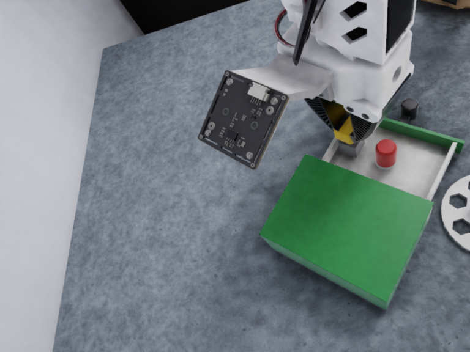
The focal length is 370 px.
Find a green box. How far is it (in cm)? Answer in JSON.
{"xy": [316, 230], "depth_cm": 25.4}
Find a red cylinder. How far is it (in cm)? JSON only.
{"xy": [387, 146], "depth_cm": 27.5}
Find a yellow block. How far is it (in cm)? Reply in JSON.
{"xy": [344, 131], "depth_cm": 27.7}
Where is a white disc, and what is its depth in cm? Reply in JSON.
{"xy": [448, 220], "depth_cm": 26.8}
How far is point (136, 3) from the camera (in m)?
0.571
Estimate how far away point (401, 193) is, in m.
0.245
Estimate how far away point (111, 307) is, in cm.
33.4
